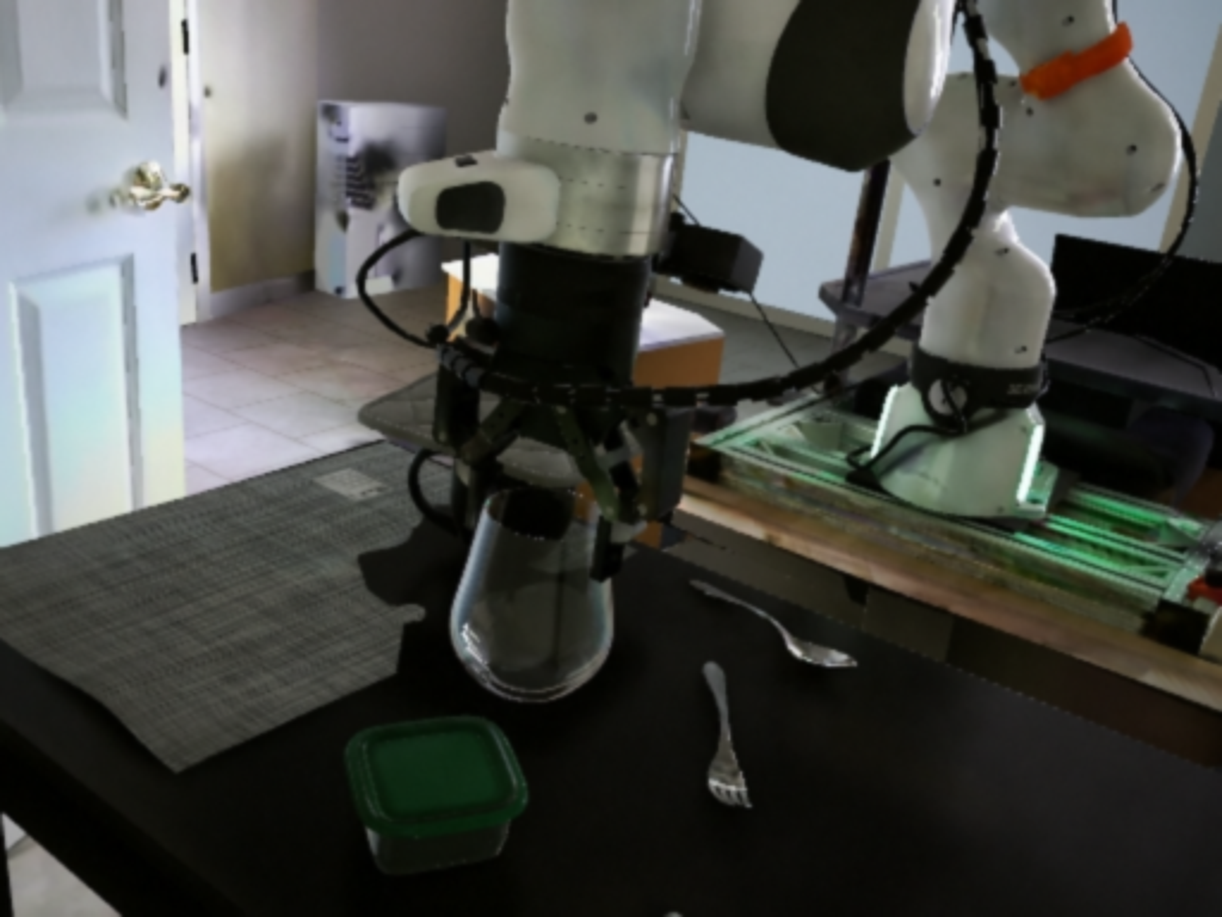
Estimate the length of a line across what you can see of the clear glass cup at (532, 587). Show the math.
True size: about 11.9 cm
Opposite edges: (532, 487), (532, 701)
Size in the image = 701 - 487 = 214 px
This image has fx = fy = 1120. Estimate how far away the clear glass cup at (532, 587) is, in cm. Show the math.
Depth = focal length * true size / size in the image = 1120 * 11.9 / 214 = 62.3 cm
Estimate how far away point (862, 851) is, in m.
0.636
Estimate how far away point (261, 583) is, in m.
0.851
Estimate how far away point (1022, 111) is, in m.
0.933
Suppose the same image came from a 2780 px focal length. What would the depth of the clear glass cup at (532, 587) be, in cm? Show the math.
Depth = focal length * true size / size in the image = 2780 * 11.9 / 214 = 154.6 cm
